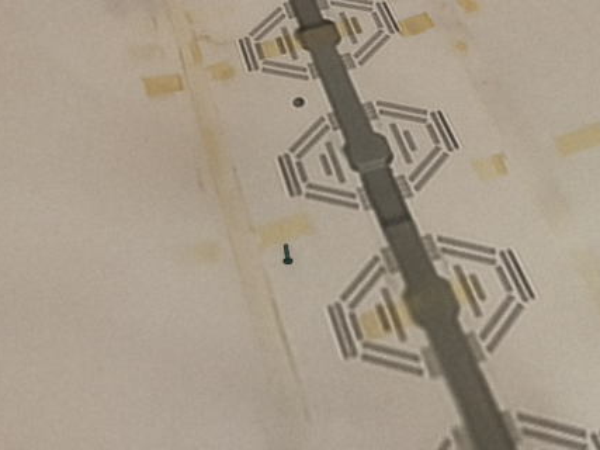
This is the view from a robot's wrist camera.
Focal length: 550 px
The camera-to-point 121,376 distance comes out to 226mm.
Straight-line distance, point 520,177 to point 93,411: 221mm.
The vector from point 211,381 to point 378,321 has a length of 77mm.
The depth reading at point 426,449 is 224mm.
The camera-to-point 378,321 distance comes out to 247mm.
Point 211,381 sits 233mm from the camera.
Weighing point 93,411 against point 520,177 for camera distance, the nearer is point 93,411.
